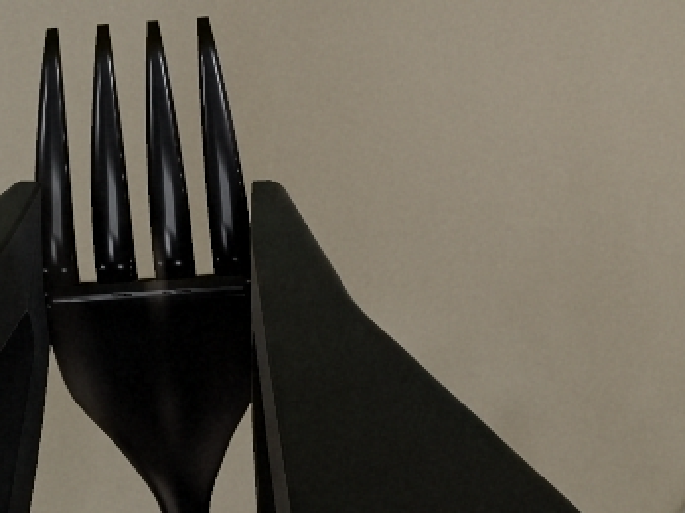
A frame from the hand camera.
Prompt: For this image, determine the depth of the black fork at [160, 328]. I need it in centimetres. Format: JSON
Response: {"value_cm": 12.6}

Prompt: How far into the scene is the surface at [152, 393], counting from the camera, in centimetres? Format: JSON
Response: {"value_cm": 13.2}

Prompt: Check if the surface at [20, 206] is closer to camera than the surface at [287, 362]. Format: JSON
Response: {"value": false}

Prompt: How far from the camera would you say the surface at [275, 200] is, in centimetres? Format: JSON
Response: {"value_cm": 11.6}

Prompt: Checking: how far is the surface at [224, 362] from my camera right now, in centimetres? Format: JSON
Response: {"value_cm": 12.9}

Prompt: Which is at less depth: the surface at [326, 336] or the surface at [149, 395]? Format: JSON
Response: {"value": "surface at [326, 336]"}

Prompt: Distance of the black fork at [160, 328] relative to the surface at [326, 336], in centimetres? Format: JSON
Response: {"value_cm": 4.3}

